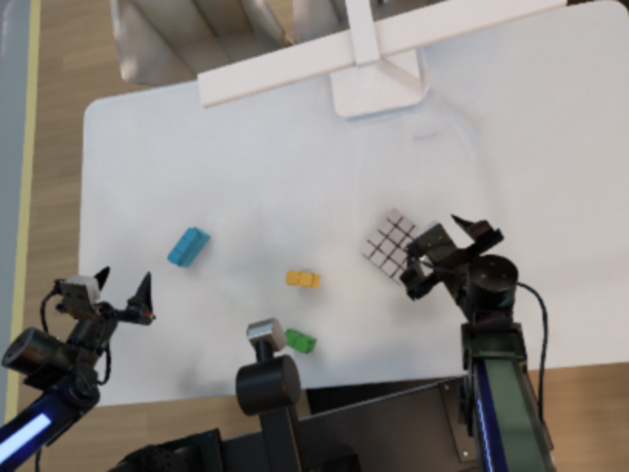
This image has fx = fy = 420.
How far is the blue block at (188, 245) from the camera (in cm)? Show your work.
Physical size ~ 9.7 cm
Endpoints: (175, 264), (201, 229)
Size in the image = sqrt((201 - 175)**2 + (264 - 229)**2) = 44 px
Distance from the camera = focal length * physical size / size in the image = 420 * 9.7 / 44 = 92.6 cm
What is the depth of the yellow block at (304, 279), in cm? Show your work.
Physical size ~ 7.3 cm
Endpoints: (285, 277), (318, 281)
Size in the image = sqrt((318 - 285)**2 + (281 - 277)**2) = 33 px
Distance from the camera = focal length * physical size / size in the image = 420 * 7.3 / 33 = 92.9 cm
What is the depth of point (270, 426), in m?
0.504
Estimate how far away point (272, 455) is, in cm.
49.8
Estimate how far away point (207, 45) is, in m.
1.332
